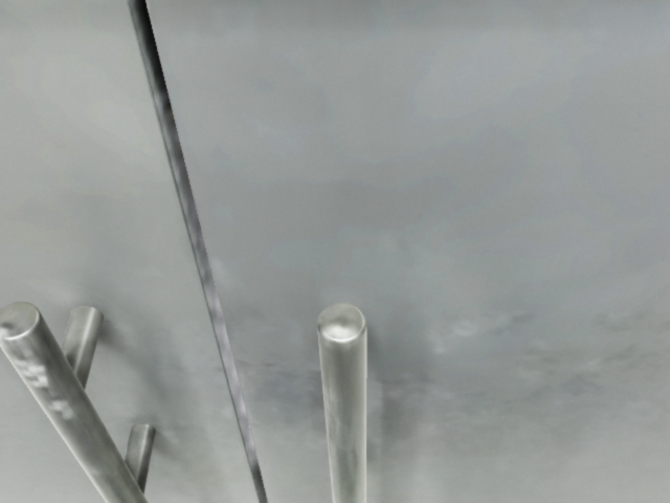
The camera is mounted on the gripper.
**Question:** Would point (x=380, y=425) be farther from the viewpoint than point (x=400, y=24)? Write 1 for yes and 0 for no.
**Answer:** 1

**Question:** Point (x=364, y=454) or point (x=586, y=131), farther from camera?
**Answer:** Point (x=364, y=454)

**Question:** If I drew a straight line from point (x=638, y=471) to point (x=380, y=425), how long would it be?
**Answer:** 11 cm

